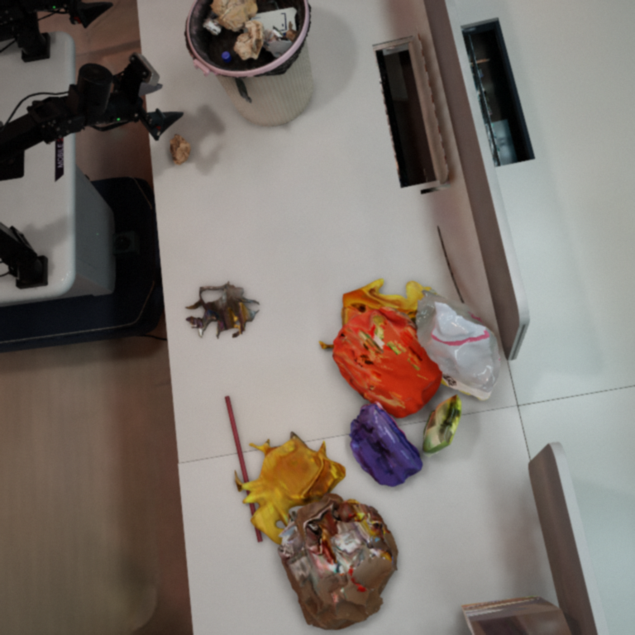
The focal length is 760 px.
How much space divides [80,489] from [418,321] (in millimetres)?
1408

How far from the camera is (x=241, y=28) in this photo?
61.47 inches

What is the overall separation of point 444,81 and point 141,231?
116.4 cm

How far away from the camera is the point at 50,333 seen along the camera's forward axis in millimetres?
2356

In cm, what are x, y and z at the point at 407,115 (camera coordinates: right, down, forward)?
(21.6, -48.7, 182.8)

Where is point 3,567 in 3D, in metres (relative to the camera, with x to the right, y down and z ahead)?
(-0.954, 0.761, 2.309)

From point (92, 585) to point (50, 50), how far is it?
1.504 metres

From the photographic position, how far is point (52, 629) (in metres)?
2.233

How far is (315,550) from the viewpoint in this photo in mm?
1378

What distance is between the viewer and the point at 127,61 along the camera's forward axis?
2.757 meters

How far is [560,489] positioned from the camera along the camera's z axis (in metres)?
1.122

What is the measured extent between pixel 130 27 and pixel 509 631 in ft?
8.098

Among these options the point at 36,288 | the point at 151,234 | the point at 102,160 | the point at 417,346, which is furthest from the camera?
the point at 102,160

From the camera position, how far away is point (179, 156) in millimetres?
1723

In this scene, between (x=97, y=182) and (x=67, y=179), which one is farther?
(x=97, y=182)

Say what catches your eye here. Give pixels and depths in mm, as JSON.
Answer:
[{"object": "green packet", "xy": [447, 415], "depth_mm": 1388}, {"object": "crumpled paper bag", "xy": [335, 592], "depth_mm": 1360}, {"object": "dark torn wrapper", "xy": [230, 310], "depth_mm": 1609}, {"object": "white plastic bag", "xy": [452, 337], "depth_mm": 1275}]

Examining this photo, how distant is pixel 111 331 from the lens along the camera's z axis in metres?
2.358

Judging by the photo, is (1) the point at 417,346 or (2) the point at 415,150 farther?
(2) the point at 415,150
